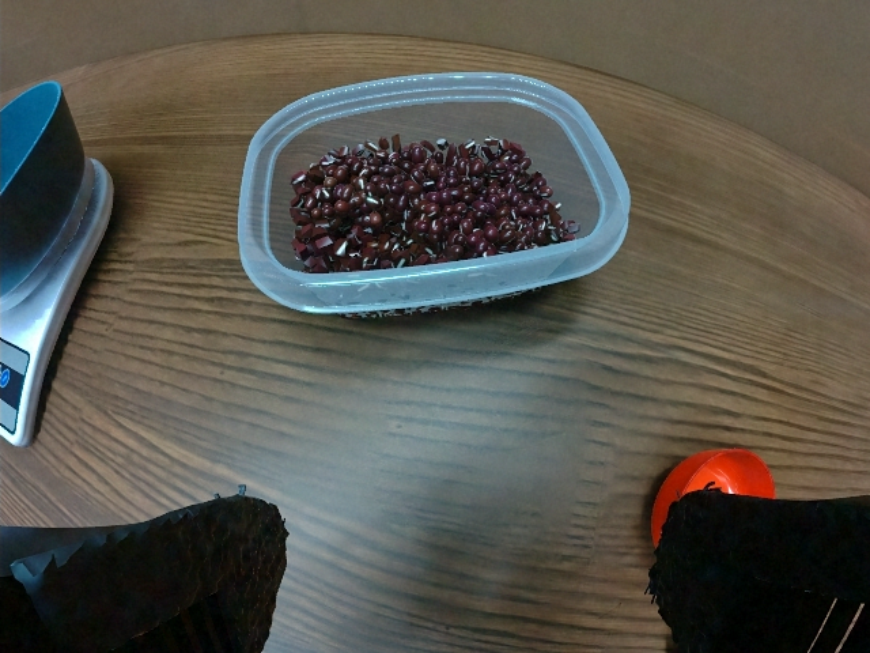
From the TCP, which is closer: pixel (825, 336) or the clear plastic container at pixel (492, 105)?

the clear plastic container

Figure out whether pixel (594, 120) lies left or right of the hand.

right

Point the gripper at pixel (131, 197): going by the camera picture, up or down?

up

